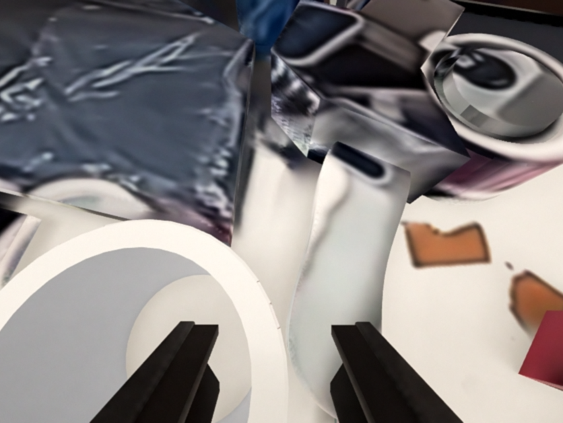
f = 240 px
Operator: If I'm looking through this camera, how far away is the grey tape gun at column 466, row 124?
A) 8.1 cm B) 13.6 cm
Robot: B)
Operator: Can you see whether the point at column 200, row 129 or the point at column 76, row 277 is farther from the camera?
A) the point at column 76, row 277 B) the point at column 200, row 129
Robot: B)
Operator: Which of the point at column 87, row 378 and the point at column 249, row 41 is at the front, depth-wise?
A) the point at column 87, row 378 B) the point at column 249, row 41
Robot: A)
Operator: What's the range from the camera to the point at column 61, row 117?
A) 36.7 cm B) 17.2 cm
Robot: B)
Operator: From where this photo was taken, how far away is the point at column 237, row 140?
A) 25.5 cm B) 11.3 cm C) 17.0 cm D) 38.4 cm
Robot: C)
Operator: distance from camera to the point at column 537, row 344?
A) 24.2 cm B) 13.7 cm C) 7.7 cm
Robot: B)
